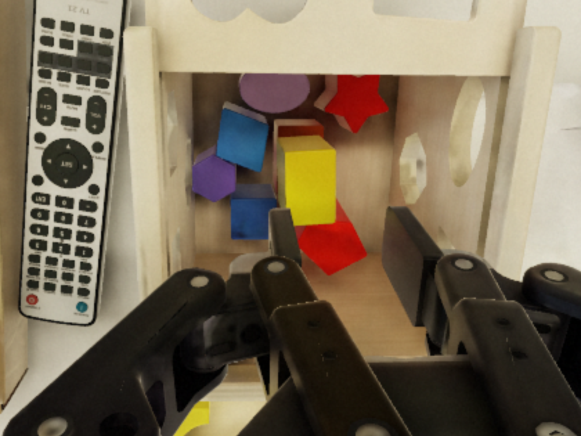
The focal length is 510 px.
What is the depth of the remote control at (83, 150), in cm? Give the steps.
Physical size ≈ 5.1 cm
Endpoints: (26, 146), (116, 153)
Size in pixels = sqrt((116 - 26)^2 + (153 - 146)^2) = 90 px
Depth = focal length * physical size / size in pixels = 510 * 5.1 / 90 = 28.9 cm
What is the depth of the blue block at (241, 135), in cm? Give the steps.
Physical size ≈ 2.5 cm
Endpoints: (218, 132), (266, 140)
Size in pixels = sqrt((266 - 218)^2 + (140 - 132)^2) = 49 px
Depth = focal length * physical size / size in pixels = 510 * 2.5 / 49 = 26.0 cm
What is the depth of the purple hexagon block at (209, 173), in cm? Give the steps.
Physical size ≈ 2.4 cm
Endpoints: (192, 173), (236, 173)
Size in pixels = 236 - 192 = 44 px
Depth = focal length * physical size / size in pixels = 510 * 2.4 / 44 = 27.8 cm
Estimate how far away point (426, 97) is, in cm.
25.1
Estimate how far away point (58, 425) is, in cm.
7.8
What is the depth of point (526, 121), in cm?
16.8
